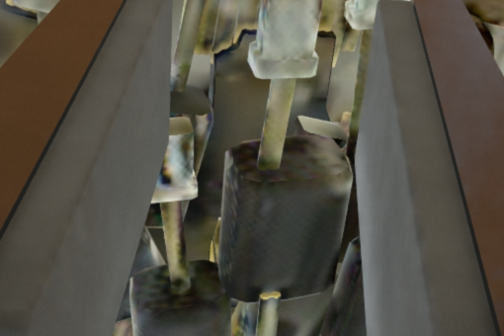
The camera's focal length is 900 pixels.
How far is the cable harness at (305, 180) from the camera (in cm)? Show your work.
Physical size ~ 1.7 cm
Edges: (223, 175), (351, 184)
Size in pixels = sqrt((351 - 223)**2 + (184 - 175)**2) = 128 px
Distance = focal length * physical size / size in pixels = 900 * 1.7 / 128 = 12.0 cm
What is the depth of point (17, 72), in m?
0.062
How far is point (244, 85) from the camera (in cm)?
14.3
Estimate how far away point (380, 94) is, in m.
0.073
